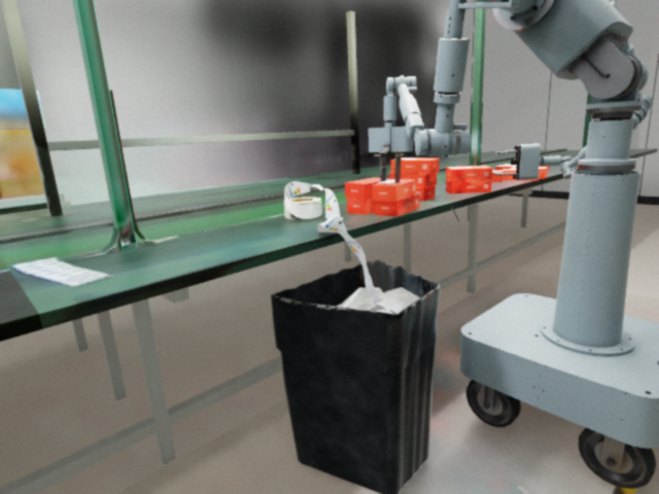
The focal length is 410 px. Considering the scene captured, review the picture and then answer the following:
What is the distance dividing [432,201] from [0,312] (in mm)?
1436

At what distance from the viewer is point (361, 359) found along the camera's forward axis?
1079 mm

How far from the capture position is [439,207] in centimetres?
159.4

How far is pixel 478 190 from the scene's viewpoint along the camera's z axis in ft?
6.168

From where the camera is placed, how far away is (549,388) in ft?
3.765

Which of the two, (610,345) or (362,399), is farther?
(610,345)

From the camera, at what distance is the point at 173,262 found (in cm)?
101.2

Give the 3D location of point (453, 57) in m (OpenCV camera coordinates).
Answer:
(0.302, -0.462, 1.008)

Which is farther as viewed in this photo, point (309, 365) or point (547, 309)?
point (547, 309)

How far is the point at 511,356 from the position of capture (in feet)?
3.981

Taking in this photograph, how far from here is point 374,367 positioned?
1.069 metres

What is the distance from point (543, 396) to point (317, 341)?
654 mm

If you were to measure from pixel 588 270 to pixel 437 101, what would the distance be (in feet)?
2.091

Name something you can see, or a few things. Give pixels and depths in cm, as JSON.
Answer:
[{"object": "white sticker", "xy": [53, 271], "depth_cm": 98.3}, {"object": "white label strip", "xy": [339, 225], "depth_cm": 116.7}, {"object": "black waste bin", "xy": [368, 355], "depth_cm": 106.3}, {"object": "white label roll", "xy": [296, 211], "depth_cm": 144.0}]

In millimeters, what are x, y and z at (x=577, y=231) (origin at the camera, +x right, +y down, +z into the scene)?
(701, -45, 1174)

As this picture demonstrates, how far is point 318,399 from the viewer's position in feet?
3.938

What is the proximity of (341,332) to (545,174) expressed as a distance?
1749 mm

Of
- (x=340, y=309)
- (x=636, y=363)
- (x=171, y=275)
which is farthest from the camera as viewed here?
(x=636, y=363)
